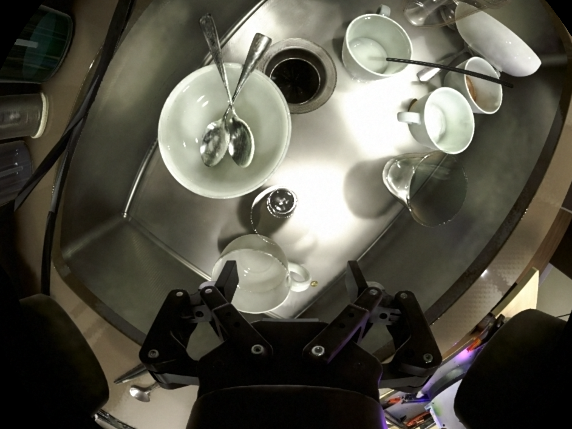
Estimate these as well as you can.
In camera coordinates, the small glass located at x=287, y=212 has a depth of 326 mm.
The range from the camera to the clear glass located at x=432, y=183 is 264 mm.
Measured from the camera, the white mug located at x=361, y=33 is 195 mm away.
From the camera's viewpoint, the farther of the white bowl located at x=218, y=145 and the surface at x=319, y=258 is the surface at x=319, y=258.
The surface at x=438, y=261 sits 231 mm from the camera.
The surface at x=138, y=192 lies at roughly 324 mm from the camera.
From the look of it, the surface at x=345, y=10 is 229 mm from the camera.
